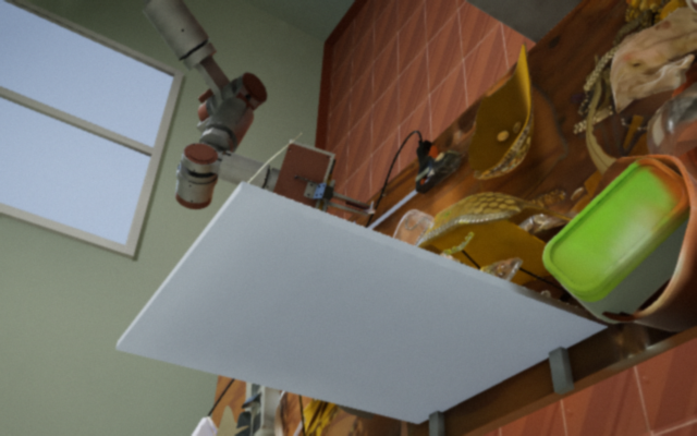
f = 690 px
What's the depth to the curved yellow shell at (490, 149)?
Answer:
Roughly 1039 millimetres.
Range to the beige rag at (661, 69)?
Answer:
Roughly 761 millimetres.
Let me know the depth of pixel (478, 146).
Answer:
Roughly 1059 millimetres.
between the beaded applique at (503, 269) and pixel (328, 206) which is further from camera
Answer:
Pixel (328, 206).
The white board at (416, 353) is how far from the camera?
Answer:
Roughly 796 millimetres.
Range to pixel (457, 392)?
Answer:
Roughly 884 millimetres.
